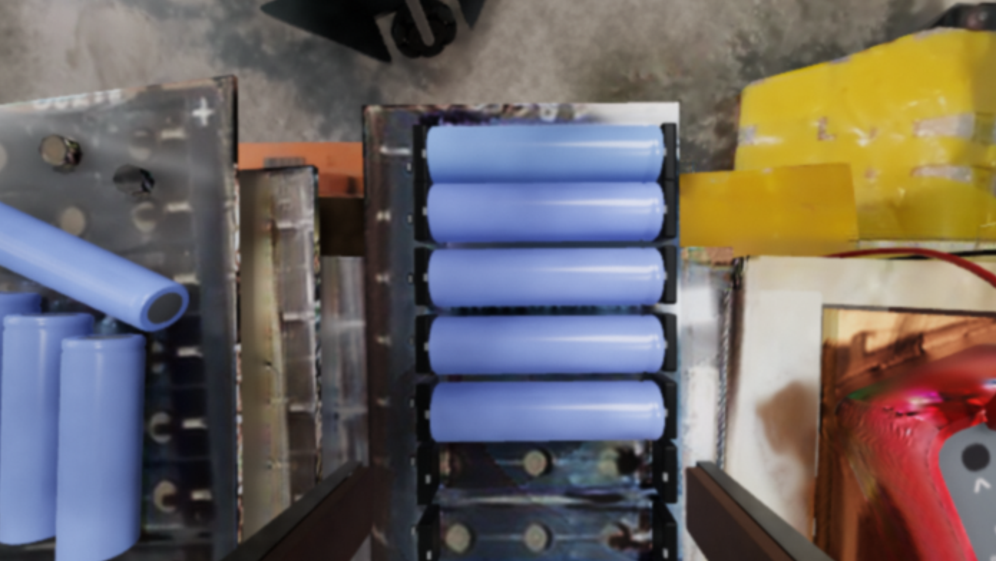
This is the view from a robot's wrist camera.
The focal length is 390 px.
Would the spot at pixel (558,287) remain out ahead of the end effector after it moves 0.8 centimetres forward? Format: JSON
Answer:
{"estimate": true}
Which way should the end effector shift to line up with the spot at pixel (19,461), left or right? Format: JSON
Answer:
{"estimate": "left"}
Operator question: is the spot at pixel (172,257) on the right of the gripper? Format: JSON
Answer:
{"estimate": false}
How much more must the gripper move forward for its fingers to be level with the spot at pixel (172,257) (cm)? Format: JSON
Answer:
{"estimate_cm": 4.3}
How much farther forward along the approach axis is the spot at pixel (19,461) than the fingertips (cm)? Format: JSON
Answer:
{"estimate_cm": 2.6}
